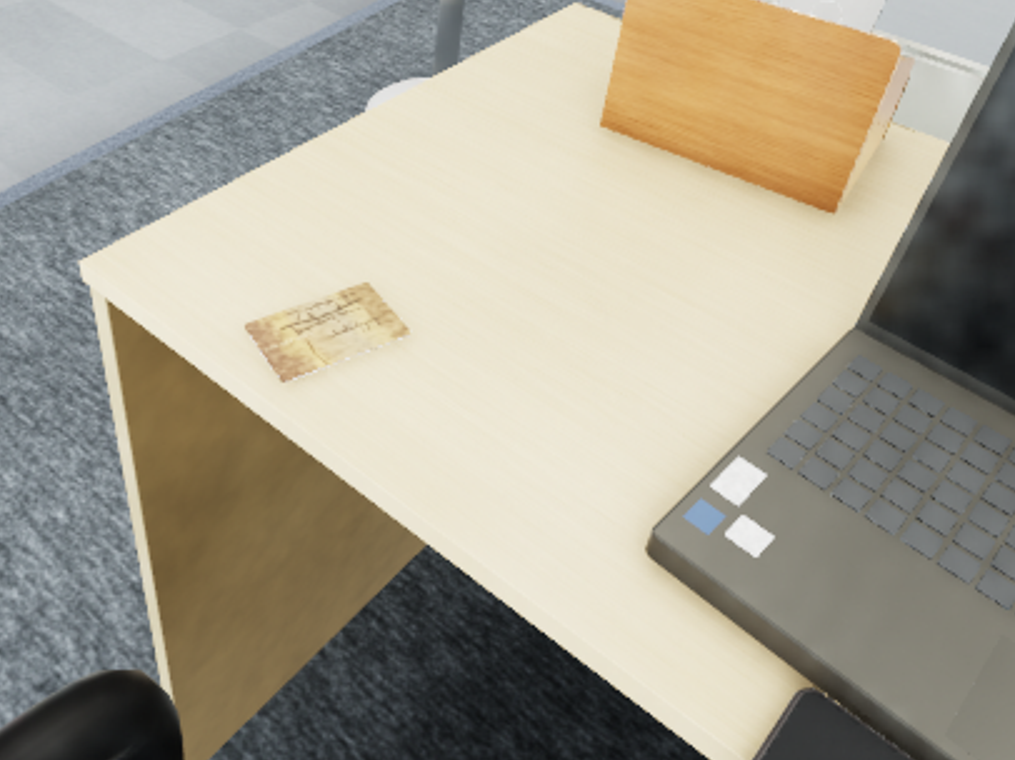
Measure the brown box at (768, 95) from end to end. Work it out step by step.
True size ≈ 20.2 cm
Edge pixels: (617, 45), (884, 134)
Size in the image = √((884 − 617)² + (134 − 45)²) = 281 px
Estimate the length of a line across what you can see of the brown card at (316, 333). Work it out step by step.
True size ≈ 8.5 cm
Edge pixels: (262, 354), (389, 306)
Size in the image = √((389 − 262)² + (354 − 306)²) = 136 px
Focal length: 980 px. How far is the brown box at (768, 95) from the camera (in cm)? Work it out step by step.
Depth = focal length × true size ÷ size in the image = 980 × 20.2 ÷ 281 = 70.4 cm
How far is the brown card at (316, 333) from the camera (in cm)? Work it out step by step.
Depth = focal length × true size ÷ size in the image = 980 × 8.5 ÷ 136 = 61.2 cm
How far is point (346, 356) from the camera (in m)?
0.56
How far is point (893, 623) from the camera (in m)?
0.43
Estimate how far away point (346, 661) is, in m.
1.17
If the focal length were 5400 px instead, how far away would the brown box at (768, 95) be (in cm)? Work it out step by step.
Depth = focal length × true size ÷ size in the image = 5400 × 20.2 ÷ 281 = 388.2 cm
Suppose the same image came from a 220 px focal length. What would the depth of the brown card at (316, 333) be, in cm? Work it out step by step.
Depth = focal length × true size ÷ size in the image = 220 × 8.5 ÷ 136 = 13.8 cm
